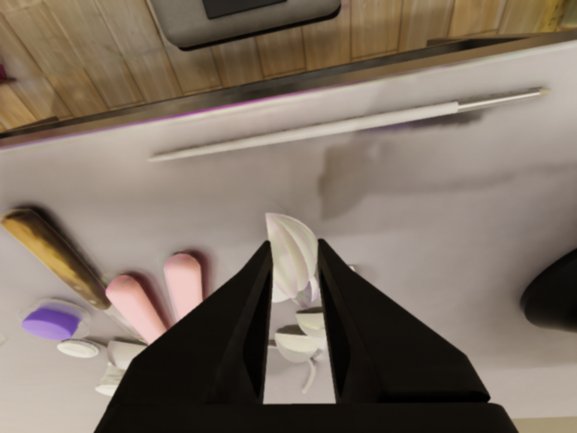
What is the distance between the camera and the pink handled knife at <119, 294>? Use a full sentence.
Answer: Looking through the camera, the pink handled knife at <119, 294> is about 18.2 cm away.
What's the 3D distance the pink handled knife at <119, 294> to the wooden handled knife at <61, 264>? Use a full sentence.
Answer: In the real scene, the pink handled knife at <119, 294> and the wooden handled knife at <61, 264> are separated by 4.5 cm, point to point.
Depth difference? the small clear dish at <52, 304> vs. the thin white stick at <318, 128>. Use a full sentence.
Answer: Relative to the camera, the small clear dish at <52, 304> is deeper than the thin white stick at <318, 128> by 9.3 cm.
